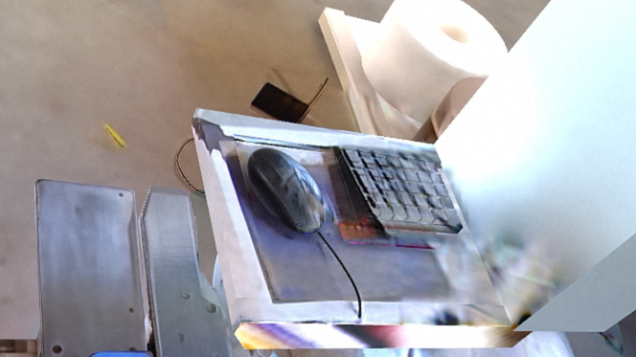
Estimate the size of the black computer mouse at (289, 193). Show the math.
Real size ~ 10.6 cm
Endpoints: (251, 154), (322, 226)
Size in the image = sqrt((322 - 251)**2 + (226 - 154)**2) = 101 px
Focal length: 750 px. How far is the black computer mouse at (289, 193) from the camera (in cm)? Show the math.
Distance from the camera = focal length * real size / size in the image = 750 * 10.6 / 101 = 78.7 cm
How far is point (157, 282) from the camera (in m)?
1.000
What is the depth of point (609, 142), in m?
0.703
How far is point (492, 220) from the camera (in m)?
0.836
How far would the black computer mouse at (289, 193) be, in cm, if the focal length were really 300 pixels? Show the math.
Distance from the camera = focal length * real size / size in the image = 300 * 10.6 / 101 = 31.5 cm
